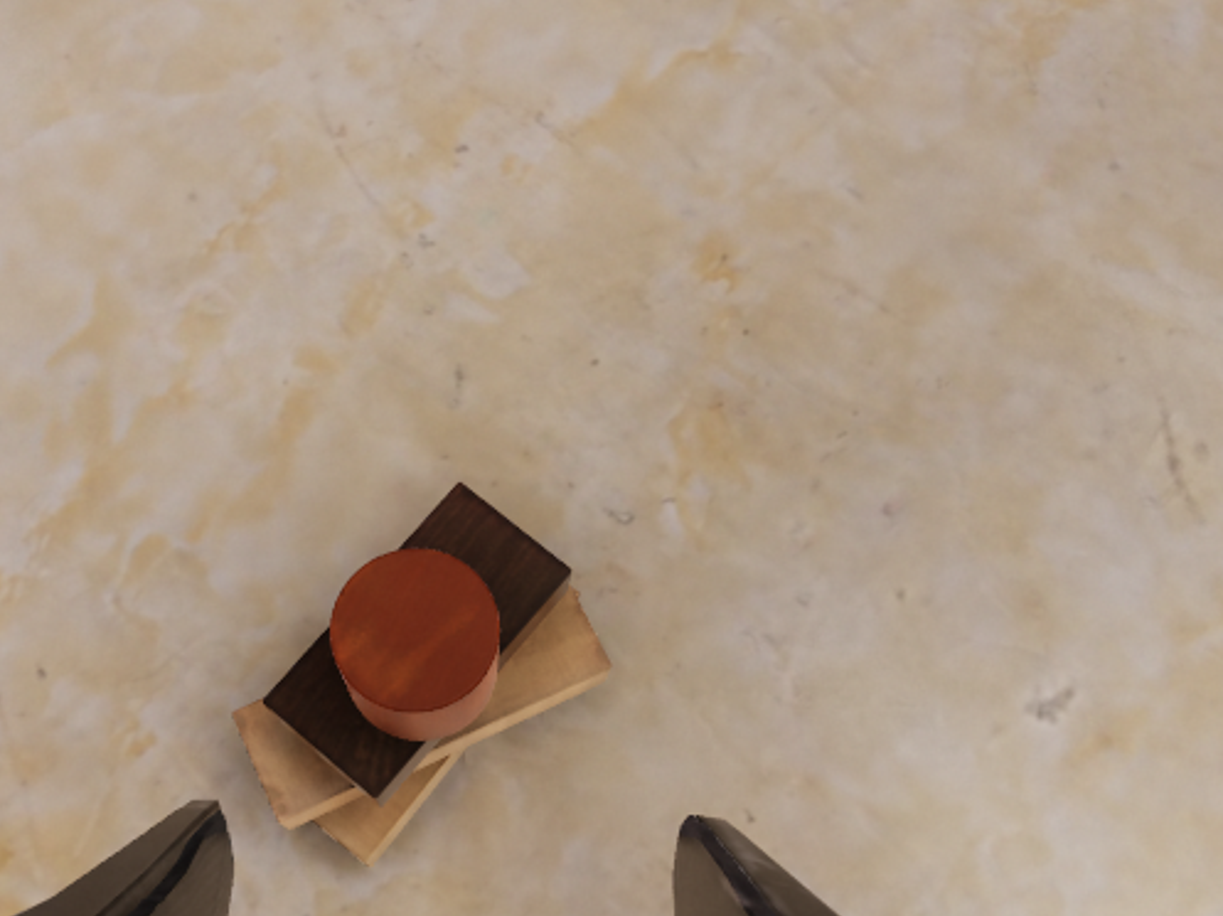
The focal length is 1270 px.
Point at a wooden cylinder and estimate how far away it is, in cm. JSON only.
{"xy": [404, 619], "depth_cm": 22.0}
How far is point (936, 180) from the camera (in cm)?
32.5
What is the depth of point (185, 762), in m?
0.291
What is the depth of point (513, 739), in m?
0.290
